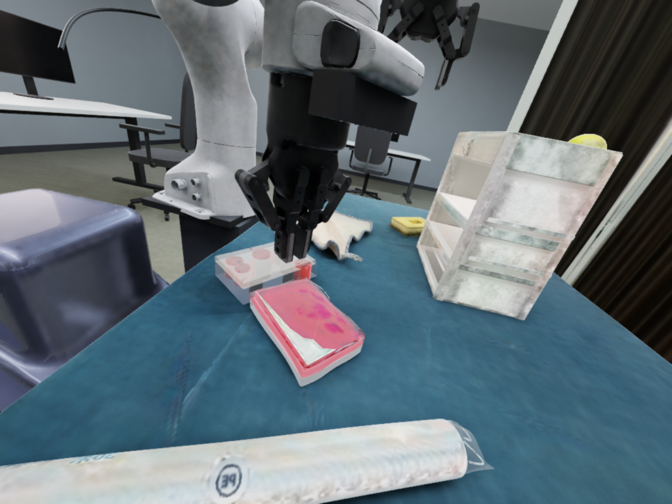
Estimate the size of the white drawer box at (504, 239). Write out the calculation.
Actual size ≈ 24.5 cm
Edge pixels: (478, 309), (543, 137)
Size in pixels = √((543 − 478)² + (309 − 137)²) = 184 px
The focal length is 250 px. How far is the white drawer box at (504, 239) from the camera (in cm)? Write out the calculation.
Depth = focal length × actual size / size in pixels = 250 × 24.5 / 184 = 33.3 cm
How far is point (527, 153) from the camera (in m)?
0.299
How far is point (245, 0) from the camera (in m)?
0.394
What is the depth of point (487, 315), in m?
0.388
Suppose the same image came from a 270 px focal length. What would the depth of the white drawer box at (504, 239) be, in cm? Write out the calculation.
Depth = focal length × actual size / size in pixels = 270 × 24.5 / 184 = 36.0 cm
